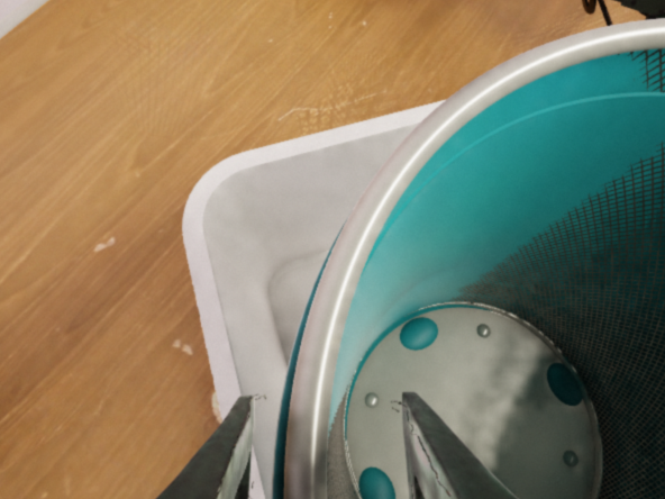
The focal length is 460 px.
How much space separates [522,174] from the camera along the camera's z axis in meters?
0.193

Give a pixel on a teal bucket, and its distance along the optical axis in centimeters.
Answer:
(538,156), 18.2 centimeters

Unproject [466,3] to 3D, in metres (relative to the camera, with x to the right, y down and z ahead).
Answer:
(0.155, -0.284, 0.524)

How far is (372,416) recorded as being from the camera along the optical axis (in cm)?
34.6

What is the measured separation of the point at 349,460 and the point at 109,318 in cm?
22.8

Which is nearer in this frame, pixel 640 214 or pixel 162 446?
pixel 640 214

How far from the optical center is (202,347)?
1.282ft

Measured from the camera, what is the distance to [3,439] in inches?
14.33

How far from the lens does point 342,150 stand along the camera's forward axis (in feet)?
0.895

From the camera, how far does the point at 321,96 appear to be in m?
0.477

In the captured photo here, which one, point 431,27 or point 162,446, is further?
point 431,27

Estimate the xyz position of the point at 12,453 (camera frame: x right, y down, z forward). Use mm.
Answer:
(-244, 155, 361)

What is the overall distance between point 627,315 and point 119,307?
377 mm

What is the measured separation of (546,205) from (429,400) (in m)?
0.185

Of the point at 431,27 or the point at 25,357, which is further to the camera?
the point at 431,27

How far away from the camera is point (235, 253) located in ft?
0.999

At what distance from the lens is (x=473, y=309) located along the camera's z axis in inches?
14.72

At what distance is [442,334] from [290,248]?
0.447 feet
